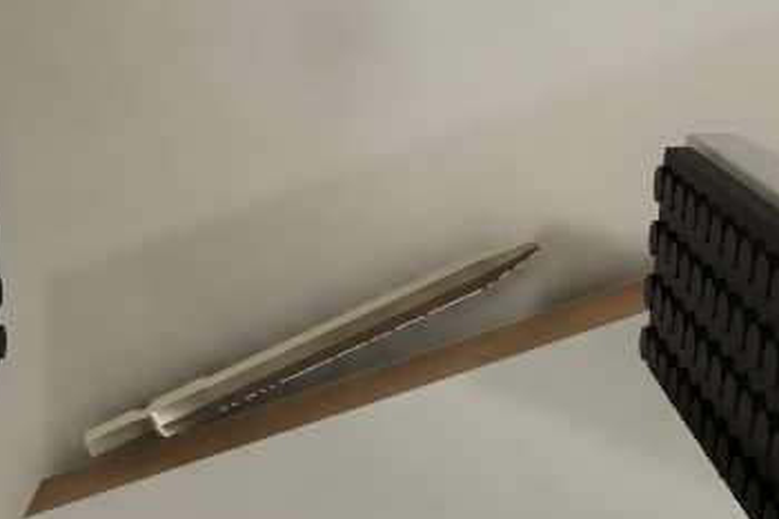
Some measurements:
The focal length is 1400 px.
Is the surface at (377,493) less than 0.1 m from where the fingers end? Write 1 for yes and 0 for no. 1
